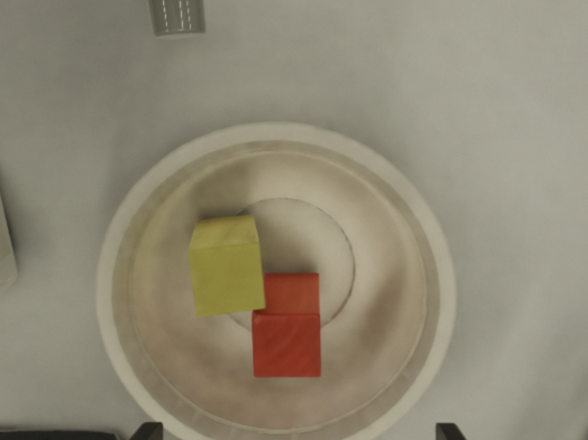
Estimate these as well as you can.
Does the gap between the lens and the red block at <297, 314> exceed 100 millimetres? Answer yes or no.
Answer:
yes
Say which is nearer to the lens: the yellow block at <230, 258> or the surface at <95, 71>.
Answer:
the yellow block at <230, 258>
Compute the depth of the clear cylinder at <169, 15> in camera coordinates. Report lengths in millimetres. Spell it out.
Answer:
two hundred fifty millimetres
What is the distance between the camera and the surface at <4, 80>? Report lengths in millimetres. Spell it out.
Answer:
two hundred eighty-four millimetres
What's the depth of the surface at <56, 104> in this frame? Report lengths in millimetres. Spell it out.
Answer:
two hundred eighty-five millimetres
I want to know how far the surface at <462, 280> is from the camera. Report lengths in millimetres. Spell it out.
Answer:
two hundred ninety-seven millimetres
Depth to the surface at <454, 0>, please. Report lengths in millimetres. Spell it out.
Answer:
two hundred sixty-nine millimetres
